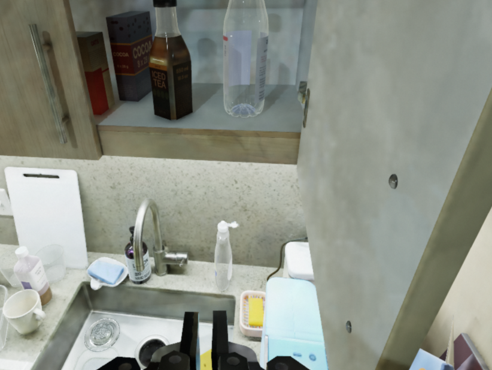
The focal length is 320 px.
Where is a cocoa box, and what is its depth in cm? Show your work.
Pixel: (133, 50)
Edge pixels: (127, 12), (141, 98)
Size in pixels = sqrt((141 - 127)^2 + (98 - 12)^2) = 87 px
Actual size: about 18.2 cm
Depth = focal length * actual size / size in pixels = 320 * 18.2 / 87 = 66.9 cm
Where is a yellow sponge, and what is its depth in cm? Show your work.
Pixel: (253, 304)
Edge pixels: (256, 298), (256, 326)
Size in pixels = 326 - 298 = 28 px
Actual size: about 8.5 cm
Depth = focal length * actual size / size in pixels = 320 * 8.5 / 28 = 97.1 cm
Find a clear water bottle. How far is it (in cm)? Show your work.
Pixel: (242, 52)
Edge pixels: (223, 47), (267, 47)
Size in pixels = 267 - 223 = 44 px
Actual size: about 7.9 cm
Depth = focal length * actual size / size in pixels = 320 * 7.9 / 44 = 57.5 cm
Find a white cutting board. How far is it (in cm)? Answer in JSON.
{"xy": [57, 210], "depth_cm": 108.0}
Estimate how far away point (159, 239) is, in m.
1.044
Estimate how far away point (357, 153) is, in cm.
24.5
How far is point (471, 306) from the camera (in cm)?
60.4
